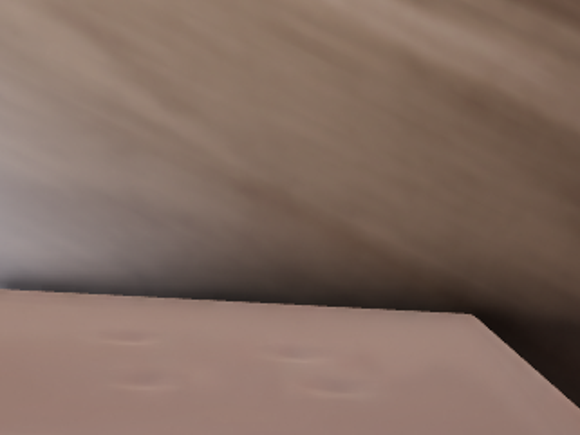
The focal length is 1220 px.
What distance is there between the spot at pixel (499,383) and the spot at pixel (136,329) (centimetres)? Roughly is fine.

3 centimetres

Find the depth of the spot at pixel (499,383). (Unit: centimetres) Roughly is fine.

9 centimetres

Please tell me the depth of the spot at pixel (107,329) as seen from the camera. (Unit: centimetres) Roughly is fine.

10 centimetres

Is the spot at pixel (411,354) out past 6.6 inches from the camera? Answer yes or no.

No

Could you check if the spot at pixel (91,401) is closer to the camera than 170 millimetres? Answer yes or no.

Yes

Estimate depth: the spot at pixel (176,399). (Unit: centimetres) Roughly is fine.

8 centimetres

